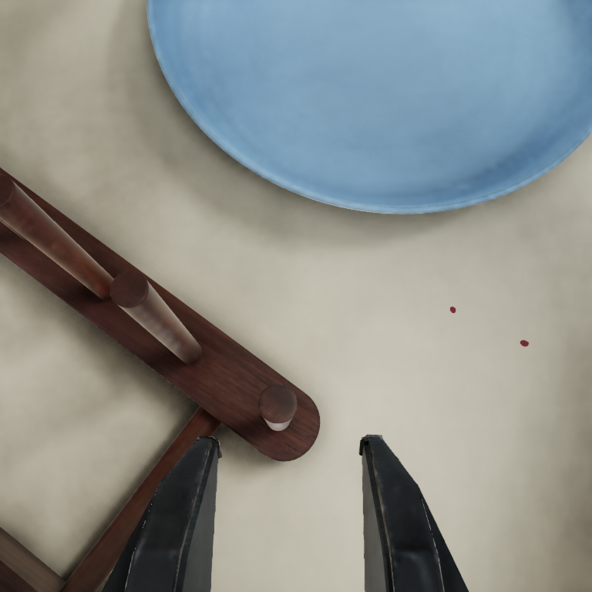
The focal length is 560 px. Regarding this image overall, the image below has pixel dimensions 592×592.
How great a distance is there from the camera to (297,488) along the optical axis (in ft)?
0.65

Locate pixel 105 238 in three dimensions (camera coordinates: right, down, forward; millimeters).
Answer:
(-76, -23, 222)

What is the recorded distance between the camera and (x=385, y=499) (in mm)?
87

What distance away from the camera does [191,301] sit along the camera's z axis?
0.22m

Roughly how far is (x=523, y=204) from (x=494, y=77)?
0.188 feet

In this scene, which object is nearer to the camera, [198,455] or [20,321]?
[198,455]

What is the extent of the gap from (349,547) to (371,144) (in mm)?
155

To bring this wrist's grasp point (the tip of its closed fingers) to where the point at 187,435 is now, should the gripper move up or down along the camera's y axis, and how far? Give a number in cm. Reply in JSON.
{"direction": "down", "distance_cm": 2.0}

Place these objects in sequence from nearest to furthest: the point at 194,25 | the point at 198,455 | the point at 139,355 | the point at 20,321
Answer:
the point at 198,455
the point at 139,355
the point at 20,321
the point at 194,25

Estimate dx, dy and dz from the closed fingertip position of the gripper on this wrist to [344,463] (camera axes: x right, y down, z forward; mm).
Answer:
(19, 33, 96)

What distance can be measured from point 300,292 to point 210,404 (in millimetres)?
57

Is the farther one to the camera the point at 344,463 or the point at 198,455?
the point at 344,463

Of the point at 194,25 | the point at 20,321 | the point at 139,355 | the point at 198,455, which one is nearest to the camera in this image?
the point at 198,455

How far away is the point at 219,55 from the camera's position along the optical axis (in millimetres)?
237

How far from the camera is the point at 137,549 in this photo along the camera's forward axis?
0.08 m

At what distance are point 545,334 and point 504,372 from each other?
2.3 cm

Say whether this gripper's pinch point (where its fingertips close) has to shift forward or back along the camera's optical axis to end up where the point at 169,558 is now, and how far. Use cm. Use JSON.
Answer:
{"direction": "back", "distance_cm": 3.0}

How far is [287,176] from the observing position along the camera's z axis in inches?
8.50

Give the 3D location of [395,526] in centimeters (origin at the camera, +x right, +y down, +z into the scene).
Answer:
(1.5, 3.4, 8.1)

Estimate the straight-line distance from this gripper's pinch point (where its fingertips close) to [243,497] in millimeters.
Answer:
103

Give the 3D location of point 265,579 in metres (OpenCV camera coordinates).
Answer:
(-0.010, 0.097, 0.191)

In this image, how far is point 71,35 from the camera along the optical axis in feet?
0.81

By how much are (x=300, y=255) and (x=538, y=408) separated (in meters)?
0.11

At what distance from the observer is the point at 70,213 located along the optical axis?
8.83 inches

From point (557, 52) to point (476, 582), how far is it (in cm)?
21.5

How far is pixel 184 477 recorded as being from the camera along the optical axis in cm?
9.3
